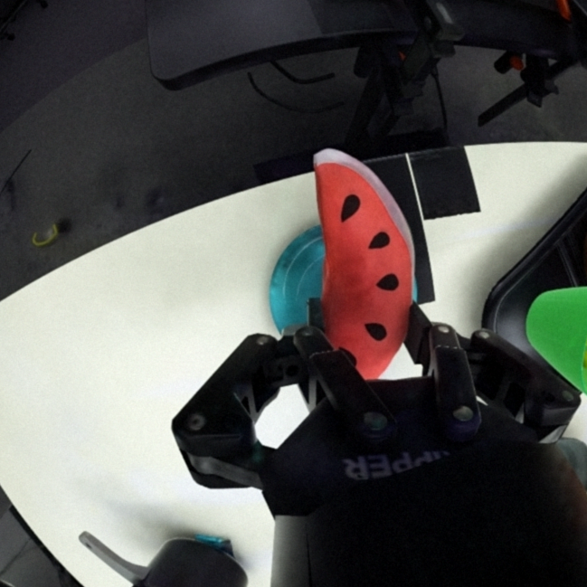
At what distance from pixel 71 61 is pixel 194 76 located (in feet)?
5.03

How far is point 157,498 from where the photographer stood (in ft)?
0.81

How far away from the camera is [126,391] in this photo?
9.00 inches

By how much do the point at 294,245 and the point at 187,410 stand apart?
0.436 ft

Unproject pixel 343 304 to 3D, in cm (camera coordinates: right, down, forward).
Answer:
(2.4, 0.5, 14.8)

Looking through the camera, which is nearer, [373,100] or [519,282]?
[519,282]

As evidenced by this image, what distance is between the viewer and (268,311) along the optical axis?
21.4 centimetres

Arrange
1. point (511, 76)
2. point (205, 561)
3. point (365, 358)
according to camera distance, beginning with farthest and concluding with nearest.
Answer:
point (511, 76) > point (205, 561) > point (365, 358)

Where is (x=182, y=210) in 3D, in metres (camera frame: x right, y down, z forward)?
(-0.375, -0.284, 0.978)

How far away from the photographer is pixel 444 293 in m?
0.21

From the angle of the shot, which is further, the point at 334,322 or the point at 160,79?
the point at 160,79

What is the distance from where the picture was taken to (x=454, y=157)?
19.2 cm

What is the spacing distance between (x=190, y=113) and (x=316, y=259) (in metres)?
1.02

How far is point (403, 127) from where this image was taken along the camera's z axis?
2.971 ft

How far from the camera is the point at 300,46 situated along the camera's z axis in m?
0.18

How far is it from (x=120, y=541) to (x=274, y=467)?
40.4 centimetres

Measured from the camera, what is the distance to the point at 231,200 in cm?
20.4
